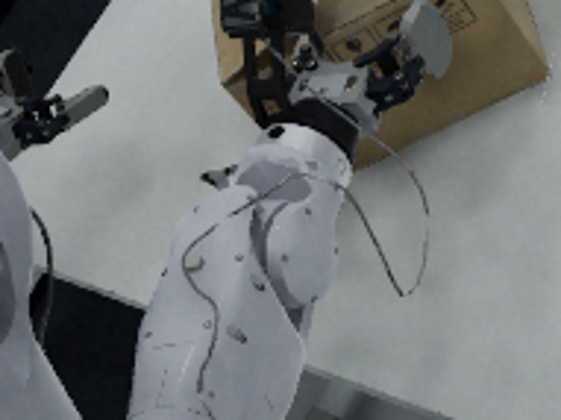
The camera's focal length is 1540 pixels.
Determine the distance from the surface at x=271, y=165 to the surface at x=39, y=127. (in feet)
roughly 1.2 ft
Answer this for the image: the surface at x=271, y=165 closer to the camera than the surface at x=39, y=127?
yes
Please give distance of the surface at x=489, y=160 from the surface at x=471, y=306. (in feet)
roughly 0.5 ft
How far does the surface at x=471, y=306 lie from the point of view of this shot? (in feet)
roughly 4.1 ft
